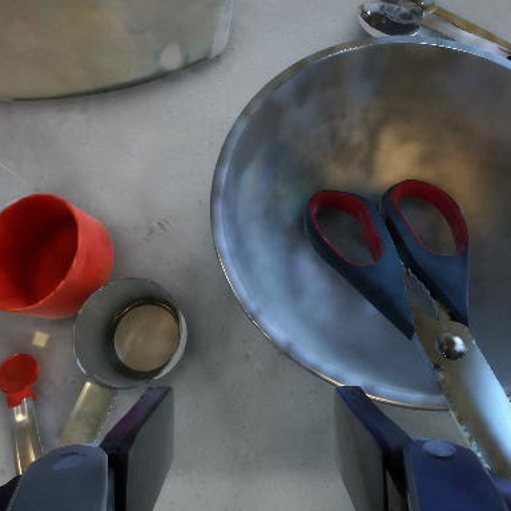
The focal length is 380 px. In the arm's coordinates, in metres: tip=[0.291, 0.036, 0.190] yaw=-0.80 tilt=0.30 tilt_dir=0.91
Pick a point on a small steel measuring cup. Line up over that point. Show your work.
Small steel measuring cup: at (125, 329)
Spot straight below the gripper: (263, 397)
Error right in the picture ≈ -0.088 m
Error up in the picture ≈ 0.042 m
Picture right, in the arm's axes = (cos(yaw), sin(yaw)) = (cos(-0.80), sin(-0.80)) = (0.697, -0.717)
Picture up, in the arm's axes = (-sin(yaw), cos(yaw)) = (0.717, 0.697)
Move = error right × picture right + error up × picture up = -0.088 × (0.697, -0.717) + 0.042 × (0.717, 0.697) = (-0.031, 0.092) m
New position = tip + move = (0.291, 0.036) + (-0.031, 0.092) = (0.260, 0.128) m
Length of the move = √((-0.031)² + 0.092²) = 0.097 m
Lined up to begin with (within 0.02 m)? 0.097 ≥ 0.02, so no
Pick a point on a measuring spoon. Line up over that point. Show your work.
Measuring spoon: at (17, 370)
Spot straight below the gripper: (263, 397)
Error right in the picture ≈ -0.152 m
Error up in the picture ≈ 0.017 m
Picture right, in the arm's axes = (cos(yaw), sin(yaw)) = (cos(-0.80), sin(-0.80)) = (0.697, -0.717)
Picture up, in the arm's axes = (-sin(yaw), cos(yaw)) = (0.717, 0.697)
Move = error right × picture right + error up × picture up = -0.152 × (0.697, -0.717) + 0.017 × (0.717, 0.697) = (-0.094, 0.121) m
New position = tip + move = (0.291, 0.036) + (-0.094, 0.121) = (0.197, 0.157) m
Length of the move = √((-0.094)² + 0.121²) = 0.153 m
Lined up to begin with (within 0.02 m)? 0.153 ≥ 0.02, so no
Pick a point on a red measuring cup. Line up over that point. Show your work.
Red measuring cup: at (39, 250)
Spot straight below the gripper: (263, 397)
Error right in the picture ≈ -0.152 m
Error up in the picture ≈ 0.095 m
Picture right, in the arm's axes = (cos(yaw), sin(yaw)) = (cos(-0.80), sin(-0.80)) = (0.697, -0.717)
Picture up, in the arm's axes = (-sin(yaw), cos(yaw)) = (0.717, 0.697)
Move = error right × picture right + error up × picture up = -0.152 × (0.697, -0.717) + 0.095 × (0.717, 0.697) = (-0.038, 0.175) m
New position = tip + move = (0.291, 0.036) + (-0.038, 0.175) = (0.253, 0.211) m
Length of the move = √((-0.038)² + 0.175²) = 0.179 m
Lined up to begin with (within 0.02 m)? 0.179 ≥ 0.02, so no
